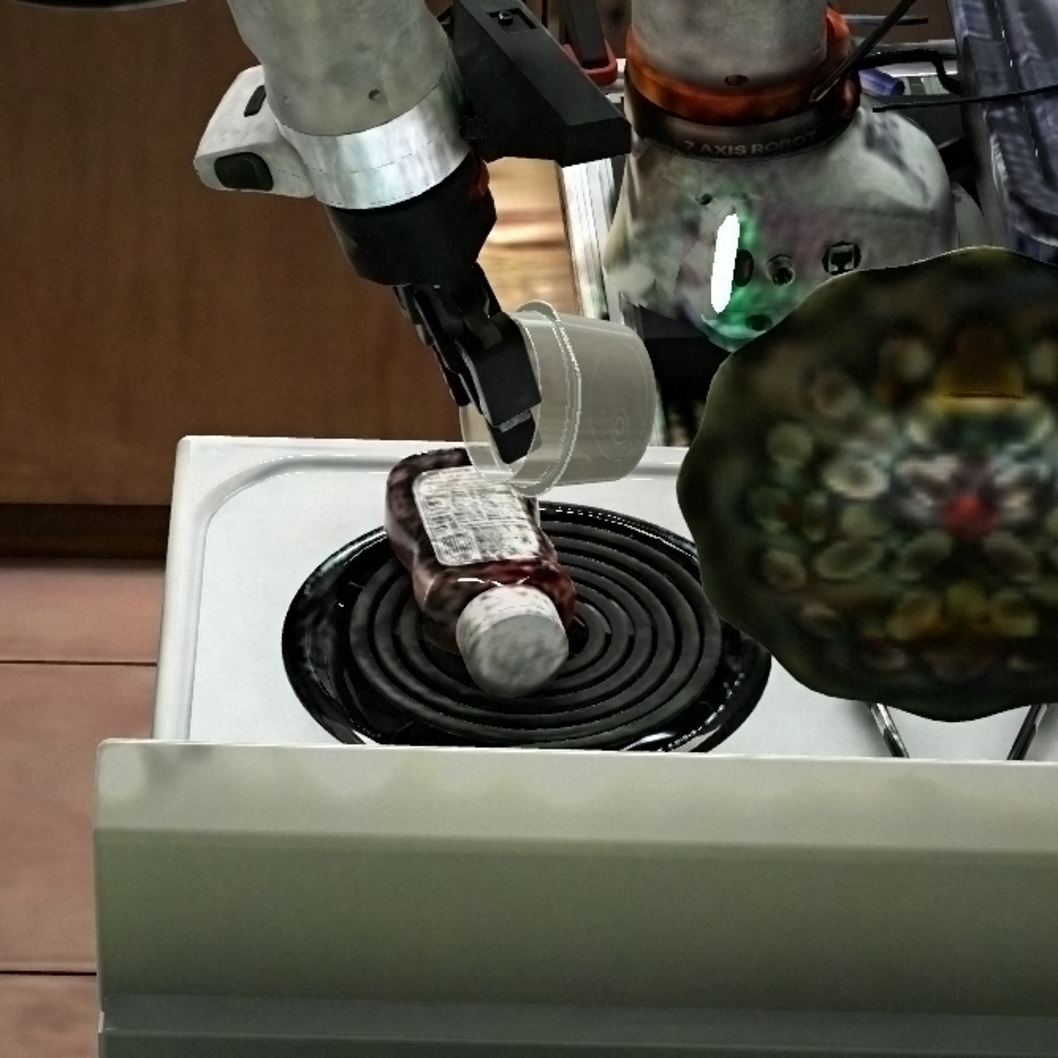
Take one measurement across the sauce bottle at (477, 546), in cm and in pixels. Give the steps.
Actual size ~ 7.3 cm
Opposite edges: (410, 574), (539, 521)
Size in the image = sqrt((539 - 410)**2 + (574 - 521)**2) = 139 px
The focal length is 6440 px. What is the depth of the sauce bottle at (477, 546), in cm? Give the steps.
Distance from the camera = focal length * actual size / size in the image = 6440 * 7.3 / 139 = 338.2 cm
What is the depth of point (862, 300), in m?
2.511
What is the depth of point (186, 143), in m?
4.530
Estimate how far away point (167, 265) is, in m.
4.591
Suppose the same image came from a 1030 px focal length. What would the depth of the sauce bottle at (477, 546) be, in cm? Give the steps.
Distance from the camera = focal length * actual size / size in the image = 1030 * 7.3 / 139 = 54.1 cm
